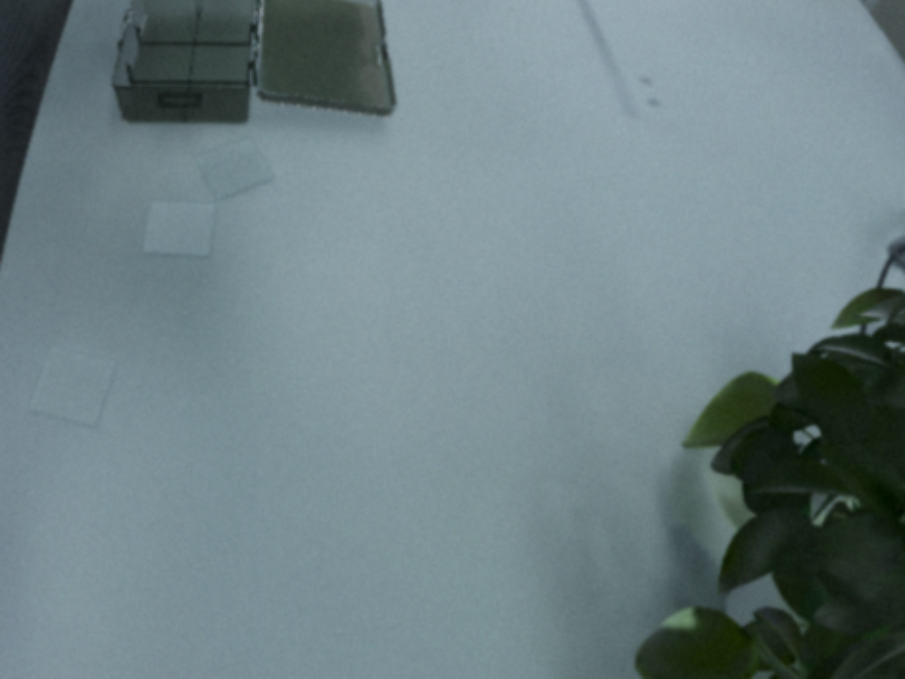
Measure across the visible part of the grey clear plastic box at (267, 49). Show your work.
True span ≈ 24.6 cm
Endpoints: (119, 49), (388, 49)
Span in the image = 388 - 119 = 269 px
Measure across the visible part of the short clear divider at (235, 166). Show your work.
True span ≈ 5.1 cm
Endpoints: (205, 178), (263, 156)
Span in the image = √((263 - 205)² + (178 - 156)²) = 62 px
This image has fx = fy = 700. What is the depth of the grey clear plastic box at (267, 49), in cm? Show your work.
Distance = focal length × true span / span in the image = 700 × 24.6 / 269 = 64.0 cm
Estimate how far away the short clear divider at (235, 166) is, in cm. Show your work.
Distance = focal length × true span / span in the image = 700 × 5.1 / 62 = 57.6 cm
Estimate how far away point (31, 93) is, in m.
0.647
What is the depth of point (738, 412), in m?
0.408
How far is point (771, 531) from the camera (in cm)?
25.6
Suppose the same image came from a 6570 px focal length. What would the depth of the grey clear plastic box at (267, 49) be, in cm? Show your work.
Distance = focal length × true span / span in the image = 6570 × 24.6 / 269 = 600.8 cm
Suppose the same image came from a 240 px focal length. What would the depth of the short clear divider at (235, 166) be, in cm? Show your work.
Distance = focal length × true span / span in the image = 240 × 5.1 / 62 = 19.7 cm
